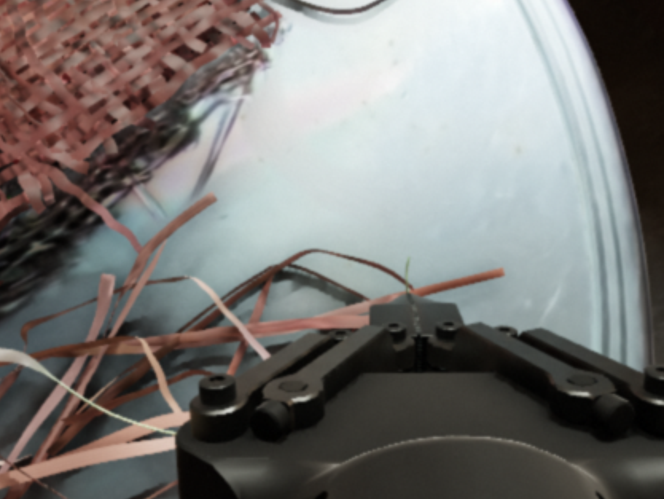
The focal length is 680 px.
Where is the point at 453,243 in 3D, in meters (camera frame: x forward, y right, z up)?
(0.378, 0.069, 0.004)

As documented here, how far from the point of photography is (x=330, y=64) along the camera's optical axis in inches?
16.72

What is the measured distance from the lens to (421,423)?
0.398 ft

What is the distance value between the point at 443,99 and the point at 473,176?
0.179 ft

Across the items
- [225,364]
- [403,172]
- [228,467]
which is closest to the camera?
[228,467]

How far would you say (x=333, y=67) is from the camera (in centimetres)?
42.4

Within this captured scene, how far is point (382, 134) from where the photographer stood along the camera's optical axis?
405mm

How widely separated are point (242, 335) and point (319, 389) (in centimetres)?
23.9

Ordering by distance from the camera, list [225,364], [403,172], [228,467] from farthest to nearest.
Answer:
[403,172]
[225,364]
[228,467]

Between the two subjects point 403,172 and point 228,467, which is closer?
point 228,467

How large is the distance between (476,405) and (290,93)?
0.323m

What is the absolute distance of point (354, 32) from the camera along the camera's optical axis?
432 mm

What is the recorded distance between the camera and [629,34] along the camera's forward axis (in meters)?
1.344

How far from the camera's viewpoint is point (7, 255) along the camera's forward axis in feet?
1.301

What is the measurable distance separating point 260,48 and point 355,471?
0.379 meters

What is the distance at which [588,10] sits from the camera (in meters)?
1.371

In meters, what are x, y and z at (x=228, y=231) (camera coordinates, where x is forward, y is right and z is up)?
(0.391, -0.058, 0.011)

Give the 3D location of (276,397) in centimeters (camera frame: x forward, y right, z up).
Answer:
(12.0, -0.9, -2.5)

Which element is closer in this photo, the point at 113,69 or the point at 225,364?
the point at 225,364

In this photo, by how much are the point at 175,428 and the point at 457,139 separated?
0.738 feet

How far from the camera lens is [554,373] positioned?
12.4 cm

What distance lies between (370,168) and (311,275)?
0.073m
